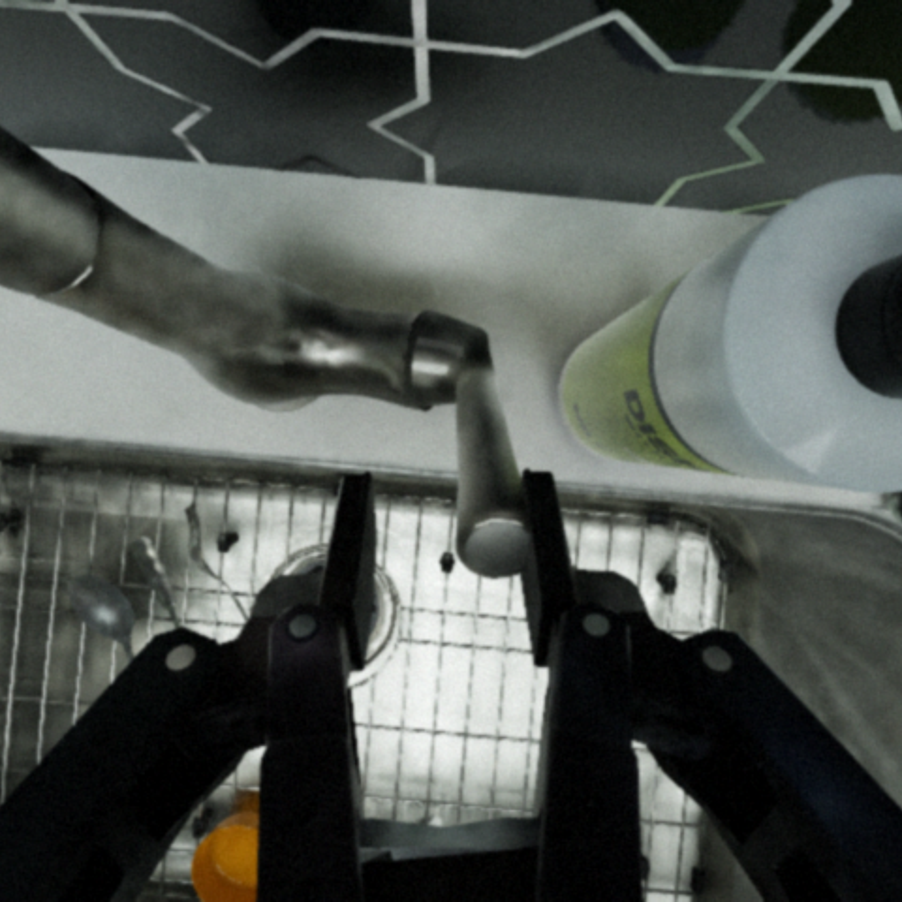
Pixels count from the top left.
### hand lined up w/ the faucet handle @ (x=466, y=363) to within 2.3 cm?
yes

### What's the distance from my viewpoint to the faucet handle? [centimeters]
20.8 cm from the camera.

### From the camera, how far is the faucet @ (x=254, y=344)? [centimeters]
20.5 cm from the camera.

### Quick one: lateral offset from the jaws to the point at (x=489, y=613)? [centimeters]
Estimate: 3.7 cm to the right.

### Would the hand remain short of the point at (x=412, y=15) following a 20 cm forward move along its axis?
no

